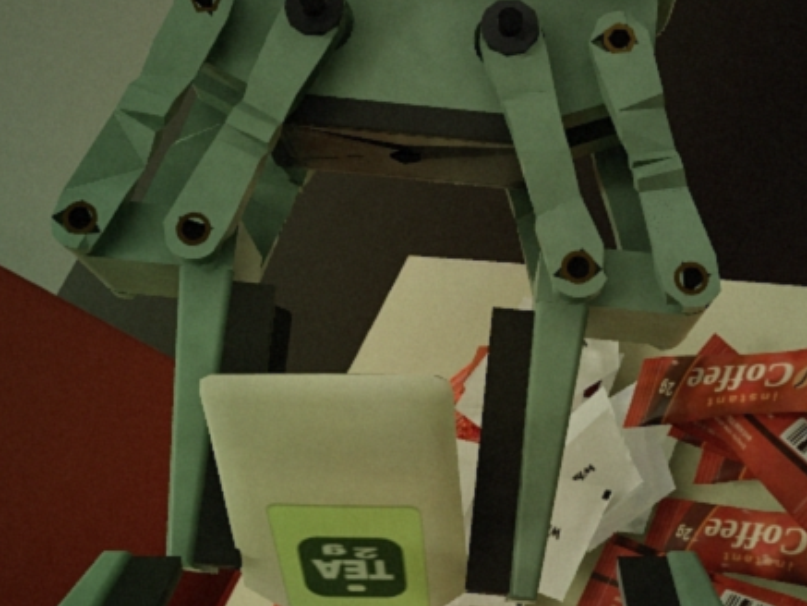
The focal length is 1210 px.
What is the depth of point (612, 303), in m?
0.212
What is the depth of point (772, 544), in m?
0.400
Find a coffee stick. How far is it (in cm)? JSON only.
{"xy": [765, 387], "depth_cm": 40.0}
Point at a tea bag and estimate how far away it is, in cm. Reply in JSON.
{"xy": [346, 466], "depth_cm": 18.6}
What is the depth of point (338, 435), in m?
0.181
